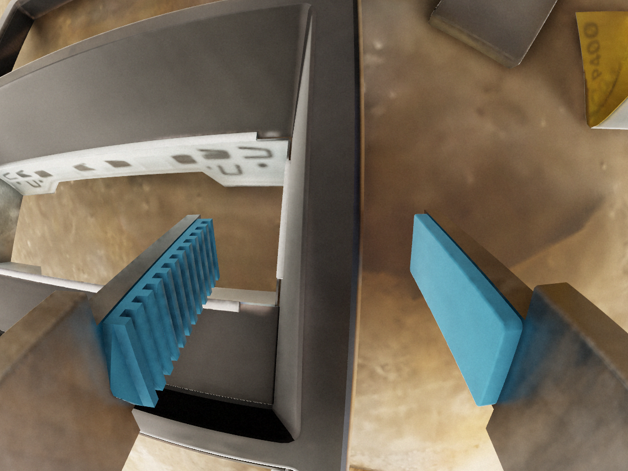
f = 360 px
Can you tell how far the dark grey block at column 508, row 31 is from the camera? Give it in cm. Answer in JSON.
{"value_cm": 12.1}

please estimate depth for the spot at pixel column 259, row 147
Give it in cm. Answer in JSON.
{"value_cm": 11.9}

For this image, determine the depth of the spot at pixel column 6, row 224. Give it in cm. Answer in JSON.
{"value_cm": 15.9}

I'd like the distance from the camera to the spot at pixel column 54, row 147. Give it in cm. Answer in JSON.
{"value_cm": 13.2}

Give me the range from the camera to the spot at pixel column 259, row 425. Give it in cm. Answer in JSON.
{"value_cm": 9.0}

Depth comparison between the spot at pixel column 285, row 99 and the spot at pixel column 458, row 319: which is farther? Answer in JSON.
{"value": "spot at pixel column 285, row 99"}

